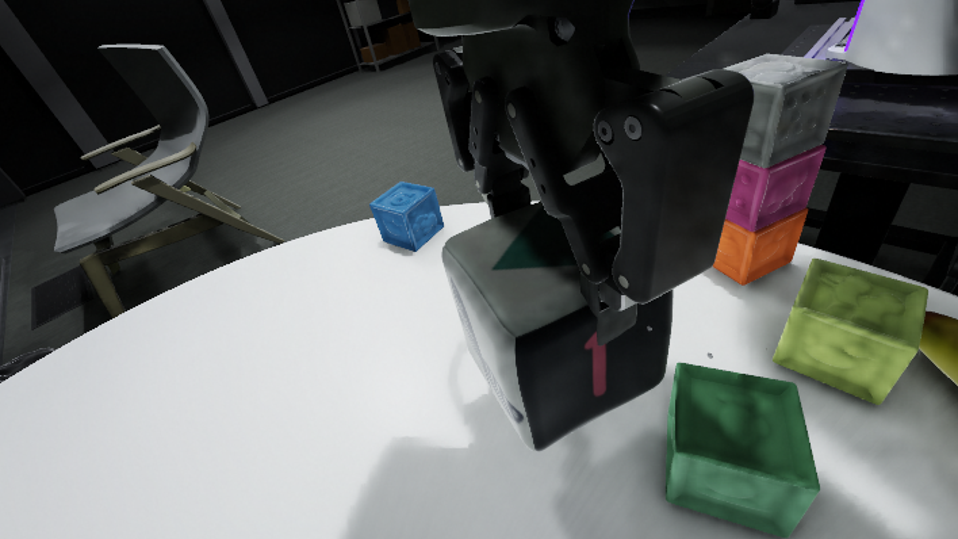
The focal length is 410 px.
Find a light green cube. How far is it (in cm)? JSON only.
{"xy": [876, 317], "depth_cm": 23.2}
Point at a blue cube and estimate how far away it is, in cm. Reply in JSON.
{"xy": [401, 209], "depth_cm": 44.4}
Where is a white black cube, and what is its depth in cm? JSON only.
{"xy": [485, 267], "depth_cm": 17.6}
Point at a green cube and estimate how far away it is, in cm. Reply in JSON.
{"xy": [735, 443], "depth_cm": 19.4}
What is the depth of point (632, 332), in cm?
16.6
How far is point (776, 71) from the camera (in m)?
0.270
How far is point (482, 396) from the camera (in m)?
0.298
